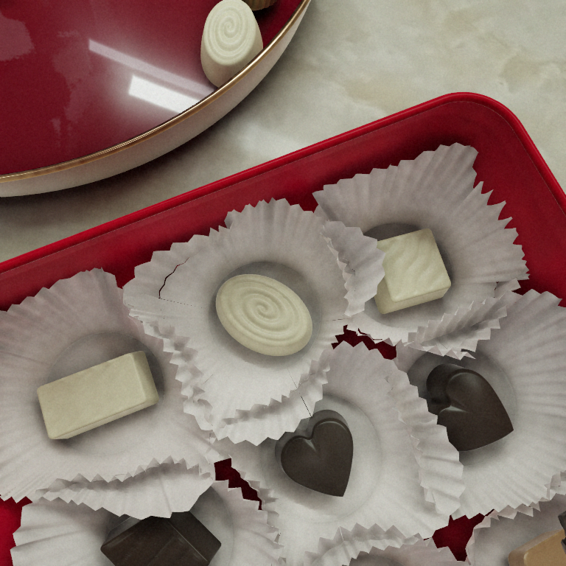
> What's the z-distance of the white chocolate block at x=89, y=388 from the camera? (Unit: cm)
13.5 centimeters
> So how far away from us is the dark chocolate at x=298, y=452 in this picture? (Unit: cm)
13.2 centimeters
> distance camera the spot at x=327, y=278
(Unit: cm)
15.3 centimeters
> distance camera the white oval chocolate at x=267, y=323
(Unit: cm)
14.0 centimeters
